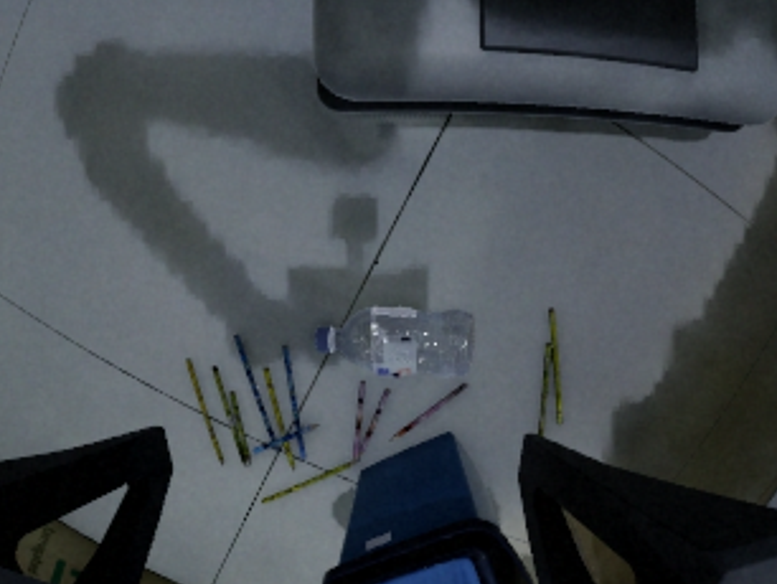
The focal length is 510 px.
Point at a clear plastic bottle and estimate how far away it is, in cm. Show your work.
Pixel: (399, 338)
Edge pixels: (327, 342), (474, 342)
Span in pixels = 474 - 327 = 147 px
True span ~ 17.5 cm
Distance from the camera = focal length * true span / span in pixels = 510 * 17.5 / 147 = 60.7 cm
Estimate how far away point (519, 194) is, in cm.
59.8
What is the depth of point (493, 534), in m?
0.456
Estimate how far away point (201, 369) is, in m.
0.662
